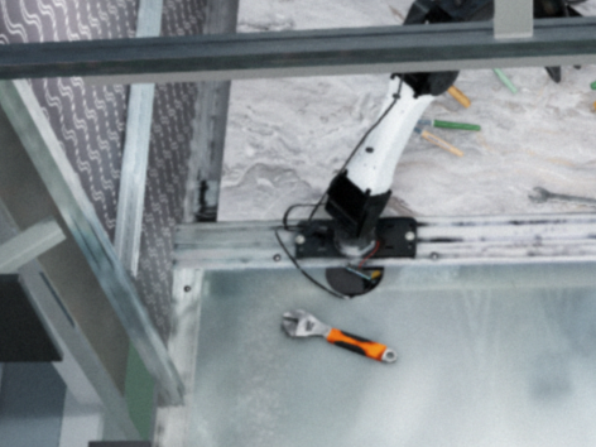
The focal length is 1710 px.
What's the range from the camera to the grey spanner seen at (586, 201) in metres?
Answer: Around 2.79 m.
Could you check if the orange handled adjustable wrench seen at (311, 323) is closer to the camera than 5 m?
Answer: yep
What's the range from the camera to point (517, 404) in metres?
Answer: The camera is 2.63 m from point (517, 404).
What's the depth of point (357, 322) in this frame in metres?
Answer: I'd say 2.75 m.
